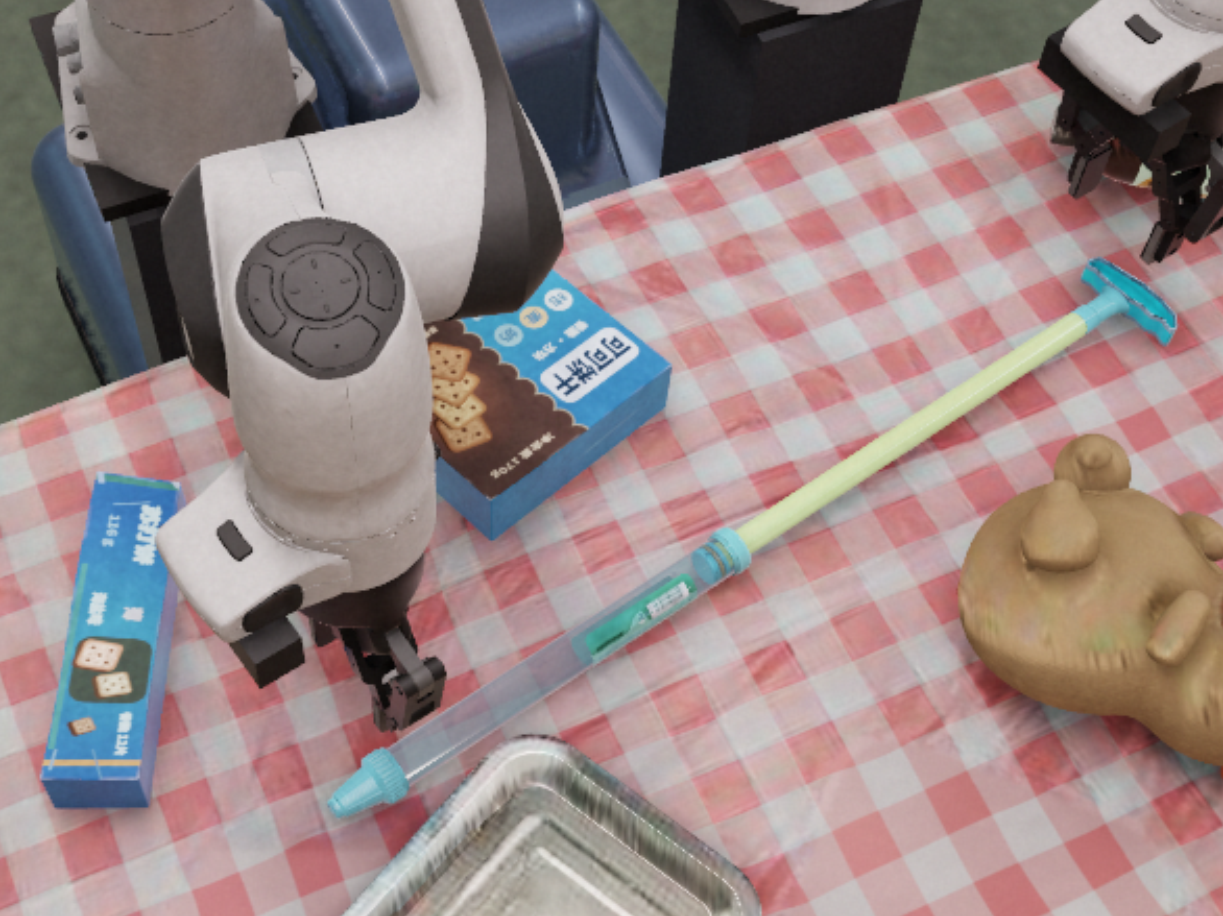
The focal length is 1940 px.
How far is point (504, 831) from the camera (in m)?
1.136
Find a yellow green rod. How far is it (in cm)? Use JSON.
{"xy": [374, 777], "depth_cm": 112.5}
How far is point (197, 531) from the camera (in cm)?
89.8
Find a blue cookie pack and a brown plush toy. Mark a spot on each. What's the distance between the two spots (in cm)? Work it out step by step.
Blue cookie pack: pixel (88, 712), depth ≈ 112.8 cm
Brown plush toy: pixel (1090, 545), depth ≈ 108.8 cm
Offset in the image plane ≈ 57.8 cm
Depth offset = 112.8 - 108.8 = 4.0 cm
Total distance = √(offset in the image plane² + depth offset²) = √(57.8² + 4.0²) = 57.9 cm
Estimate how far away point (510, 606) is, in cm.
122.0
